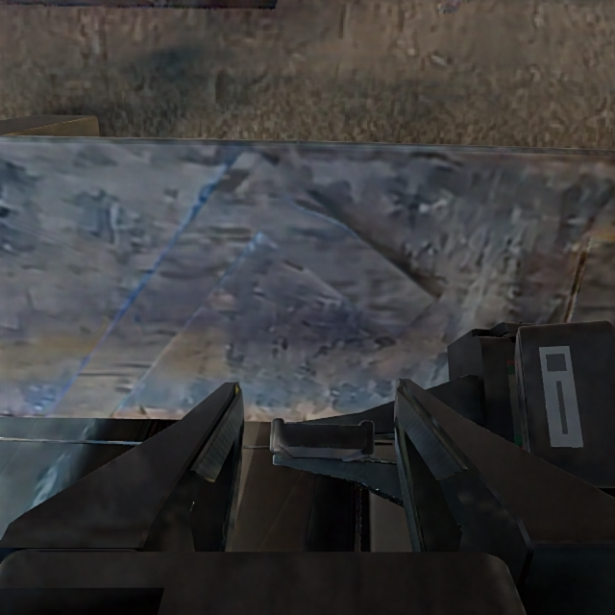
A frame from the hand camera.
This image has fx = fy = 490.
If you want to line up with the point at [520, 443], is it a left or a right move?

right

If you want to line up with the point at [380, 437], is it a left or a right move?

right

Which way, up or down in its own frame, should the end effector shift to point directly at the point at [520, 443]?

down

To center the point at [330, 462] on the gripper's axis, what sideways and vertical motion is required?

0.5cm to the right, 4.7cm down

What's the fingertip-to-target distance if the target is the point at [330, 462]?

5.3cm

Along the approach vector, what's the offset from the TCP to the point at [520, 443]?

1.7cm

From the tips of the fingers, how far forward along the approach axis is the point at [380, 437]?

2.7cm

